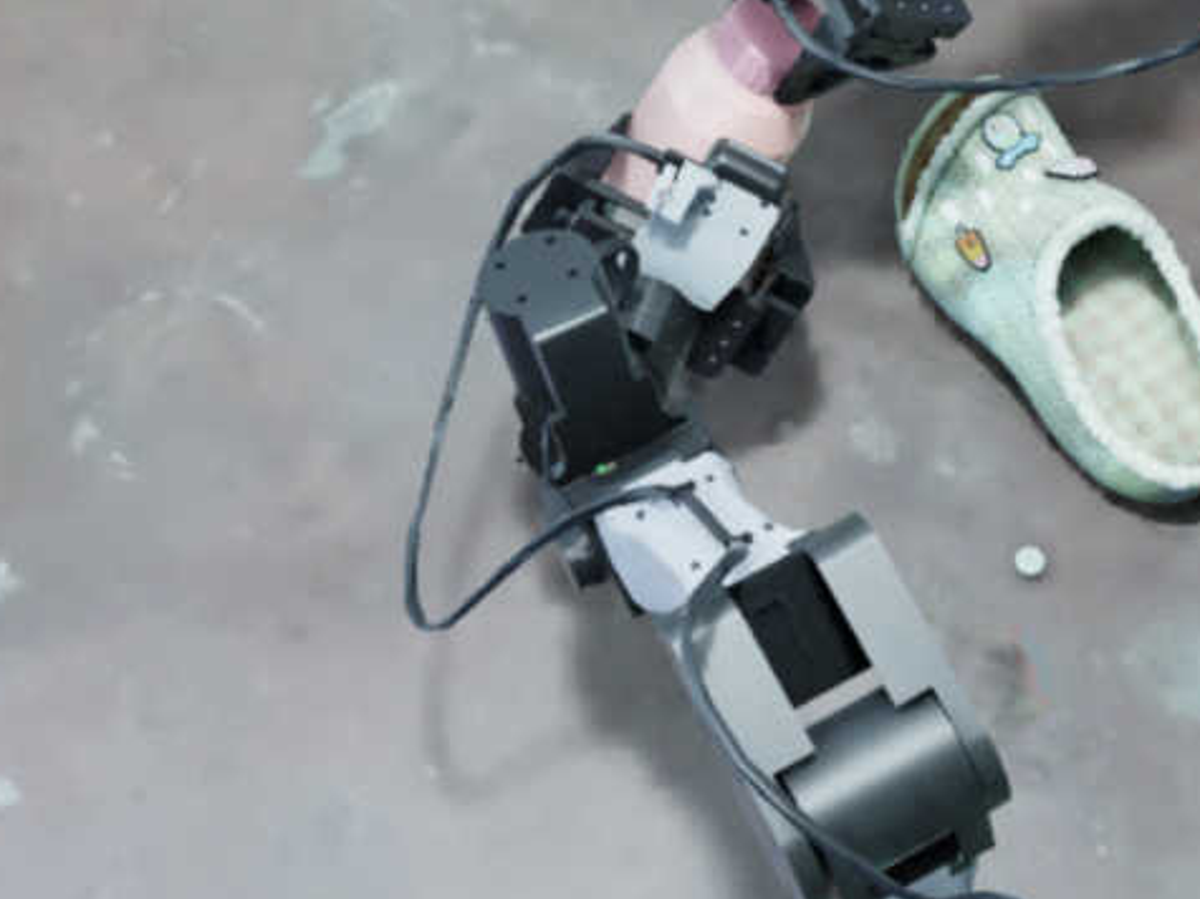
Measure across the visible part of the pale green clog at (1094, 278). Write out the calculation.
Actual span ≈ 11.0 cm
Endpoints: (1000, 360), (1159, 222)
Span in the image = √((1159 − 1000)² + (360 − 222)²) = 211 px
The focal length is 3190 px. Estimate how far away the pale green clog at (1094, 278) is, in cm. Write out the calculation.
Distance from the camera = focal length × actual span / span in the image = 3190 × 11.0 / 211 = 166.3 cm
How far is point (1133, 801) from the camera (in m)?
1.616
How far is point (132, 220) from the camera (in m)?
1.770
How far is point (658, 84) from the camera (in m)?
1.594
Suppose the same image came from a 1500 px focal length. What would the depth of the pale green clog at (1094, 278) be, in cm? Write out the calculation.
Distance from the camera = focal length × actual span / span in the image = 1500 × 11.0 / 211 = 78.2 cm
